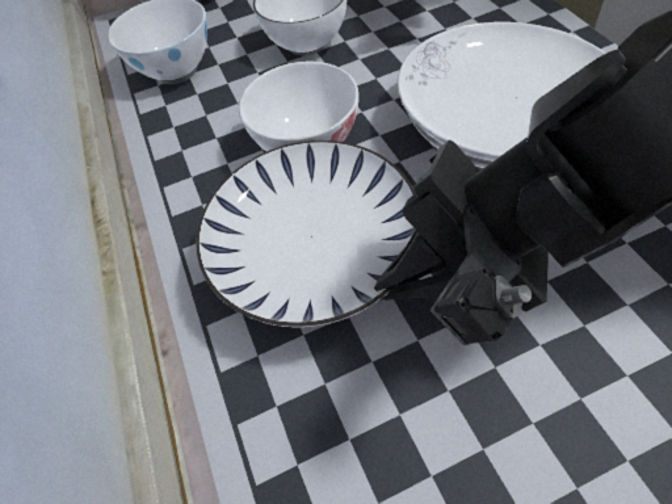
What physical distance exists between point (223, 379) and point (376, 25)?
1.599 feet

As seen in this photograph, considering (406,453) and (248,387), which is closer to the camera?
(406,453)

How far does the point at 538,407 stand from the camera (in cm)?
34.3

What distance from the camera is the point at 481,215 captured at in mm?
276

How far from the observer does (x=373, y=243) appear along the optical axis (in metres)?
0.395

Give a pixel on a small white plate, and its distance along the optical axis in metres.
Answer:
(276, 248), 0.404 metres

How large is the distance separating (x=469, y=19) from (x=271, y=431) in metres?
0.544

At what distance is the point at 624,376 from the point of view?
1.145 feet

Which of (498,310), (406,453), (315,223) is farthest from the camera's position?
(315,223)

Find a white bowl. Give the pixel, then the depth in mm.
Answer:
(280,91), 517 mm

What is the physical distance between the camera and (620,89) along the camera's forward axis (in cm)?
21.9

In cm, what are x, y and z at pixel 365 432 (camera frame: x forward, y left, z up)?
(34.6, -2.1, -12.7)

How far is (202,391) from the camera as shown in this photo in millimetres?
376

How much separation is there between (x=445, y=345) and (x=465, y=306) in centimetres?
17.0

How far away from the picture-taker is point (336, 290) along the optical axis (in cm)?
37.5

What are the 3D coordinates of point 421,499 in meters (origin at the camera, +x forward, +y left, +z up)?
(0.318, -0.056, -0.160)

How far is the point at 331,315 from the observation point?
1.154ft

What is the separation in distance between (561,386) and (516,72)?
1.093 feet

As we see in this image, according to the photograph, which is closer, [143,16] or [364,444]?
[364,444]
